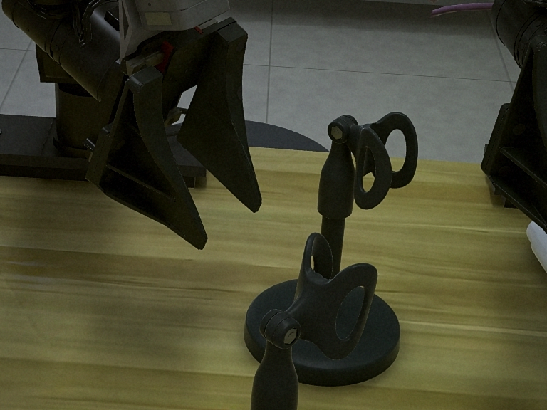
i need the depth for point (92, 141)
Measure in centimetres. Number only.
80
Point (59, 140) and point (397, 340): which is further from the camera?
point (59, 140)
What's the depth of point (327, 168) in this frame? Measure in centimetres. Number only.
83
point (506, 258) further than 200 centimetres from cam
nope
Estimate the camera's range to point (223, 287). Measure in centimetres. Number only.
96
